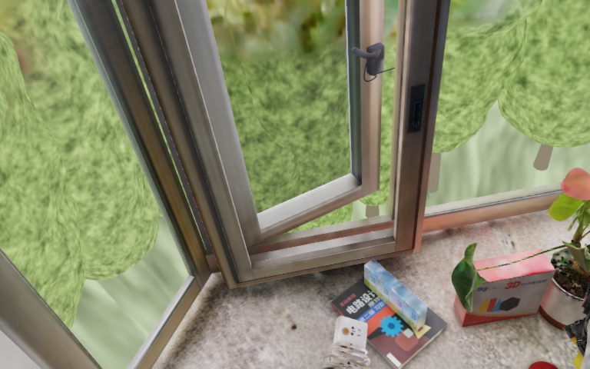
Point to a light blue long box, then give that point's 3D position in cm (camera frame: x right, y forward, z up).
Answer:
(401, 306), at (28.6, 131.4, -32.7)

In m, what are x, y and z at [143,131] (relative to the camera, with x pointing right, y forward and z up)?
(-0.341, 1.101, 0.118)

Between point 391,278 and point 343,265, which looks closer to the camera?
point 391,278

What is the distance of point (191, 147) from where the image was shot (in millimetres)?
1063

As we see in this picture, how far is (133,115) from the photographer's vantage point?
3.476ft

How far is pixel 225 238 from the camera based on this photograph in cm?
128.7

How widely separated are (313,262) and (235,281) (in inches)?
9.26

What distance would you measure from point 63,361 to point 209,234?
1.416 ft

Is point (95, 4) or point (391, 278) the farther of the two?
point (391, 278)

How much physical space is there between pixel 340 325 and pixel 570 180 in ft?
2.087

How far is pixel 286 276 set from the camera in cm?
144.8

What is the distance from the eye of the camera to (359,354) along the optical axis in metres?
1.219

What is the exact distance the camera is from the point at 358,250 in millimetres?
1410

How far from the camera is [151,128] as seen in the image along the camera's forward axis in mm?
1126

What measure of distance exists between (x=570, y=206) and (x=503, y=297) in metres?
0.291

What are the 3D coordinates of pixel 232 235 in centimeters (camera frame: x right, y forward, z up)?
(-16.4, 127.9, -13.3)

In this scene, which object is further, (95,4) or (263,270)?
(263,270)

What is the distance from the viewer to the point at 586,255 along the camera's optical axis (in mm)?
1042

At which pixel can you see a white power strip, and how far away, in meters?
(347, 347), 1.237 meters
